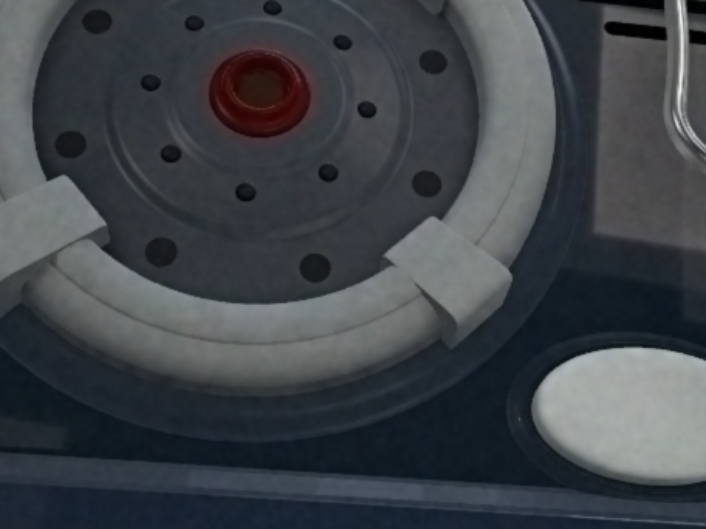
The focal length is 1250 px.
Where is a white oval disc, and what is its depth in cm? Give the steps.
Location: (678, 436)
Edges: (649, 348), (649, 485)
Size in the image = 485 - 348 = 137 px
True size ≈ 1.7 cm
Depth = focal length * true size / size in the image = 1250 * 1.7 / 137 = 15.5 cm
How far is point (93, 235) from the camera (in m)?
0.151
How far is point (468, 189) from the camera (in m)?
0.160
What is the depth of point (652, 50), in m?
0.184
